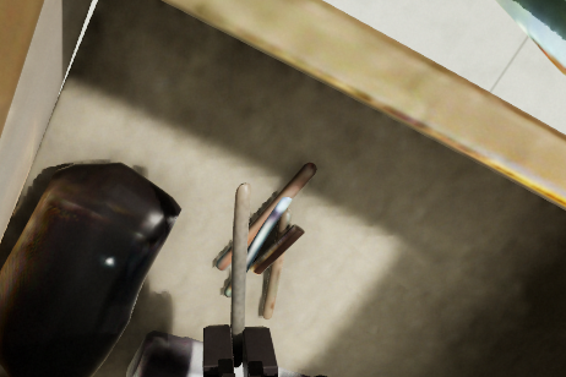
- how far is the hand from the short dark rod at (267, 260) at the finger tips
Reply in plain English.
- The distance separating the short dark rod at (267, 260) from the fingertips is 34 millimetres.
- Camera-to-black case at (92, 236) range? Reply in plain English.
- The black case has a depth from the camera of 184 millimetres.
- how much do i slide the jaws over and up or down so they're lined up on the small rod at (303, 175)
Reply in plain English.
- Lining the jaws up with the small rod at (303, 175) requires a translation of 25 millimetres right and 39 millimetres up.
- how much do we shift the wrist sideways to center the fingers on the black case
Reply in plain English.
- The lateral move that lines the hand up with the black case is 45 millimetres left.
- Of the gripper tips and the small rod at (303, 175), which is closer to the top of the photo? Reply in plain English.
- The small rod at (303, 175) is nearer the top of the photo than the gripper tips.
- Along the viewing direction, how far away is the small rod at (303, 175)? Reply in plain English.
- The camera is separated from the small rod at (303, 175) by 196 millimetres.
